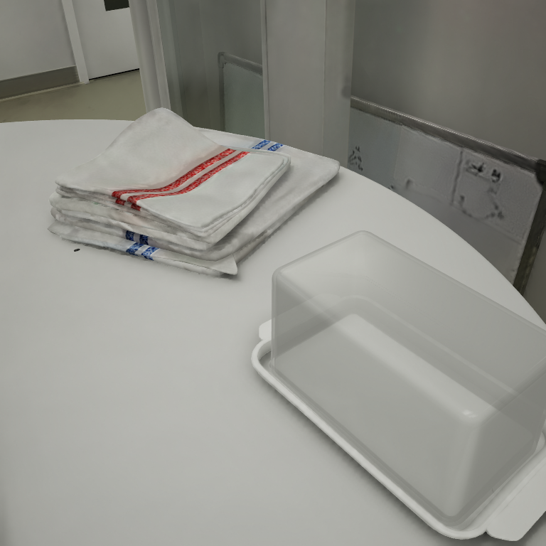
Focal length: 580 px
Could you estimate how far the folded towel near (123, 190) is from the camera?
Answer:
about 44.0 cm
Between the plastic container near (519, 514) and point (414, 57), what's closest to the camera?
Answer:
the plastic container near (519, 514)
What is the direct line distance between the plastic container near (519, 514) and point (360, 88)?
Answer:
about 101.2 cm
Find the distance between the folded towel near (123, 190) and point (146, 183).
Answer:
about 4.0 cm
Which is further off, point (446, 257) or point (360, 88)?
Answer:
point (360, 88)
